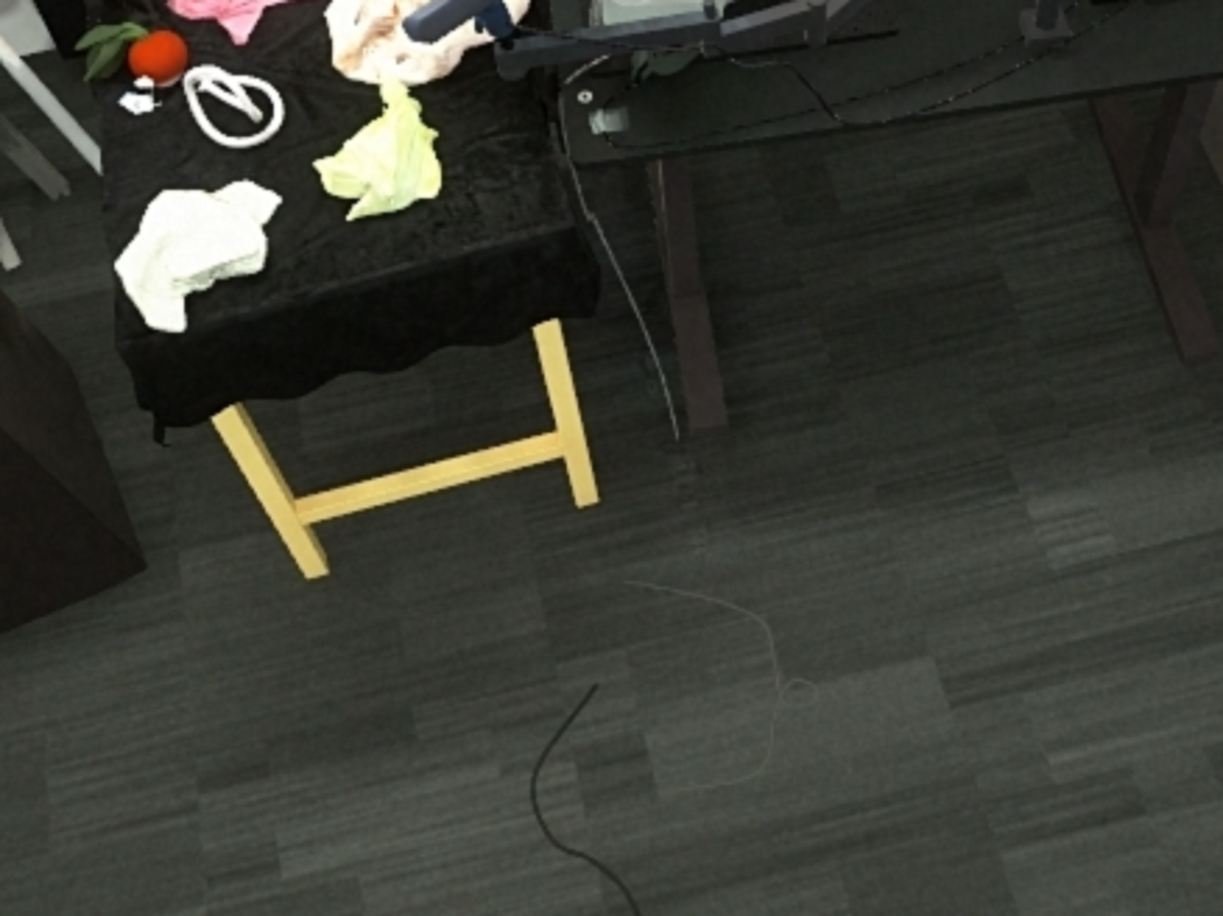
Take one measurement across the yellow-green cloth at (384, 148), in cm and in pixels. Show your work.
True size ≈ 15.4 cm
Opposite edges: (326, 189), (421, 123)
Apparent size = √((421 - 326)² + (189 - 123)²) = 116 px
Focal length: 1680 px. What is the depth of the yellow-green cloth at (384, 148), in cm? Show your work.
Depth = focal length · true size / apparent size = 1680 · 15.4 / 116 = 223.0 cm
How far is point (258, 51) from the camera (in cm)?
241.1
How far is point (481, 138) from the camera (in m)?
2.297
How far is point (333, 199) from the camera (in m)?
2.259
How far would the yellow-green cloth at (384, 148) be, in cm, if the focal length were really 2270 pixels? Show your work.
Depth = focal length · true size / apparent size = 2270 · 15.4 / 116 = 301.4 cm
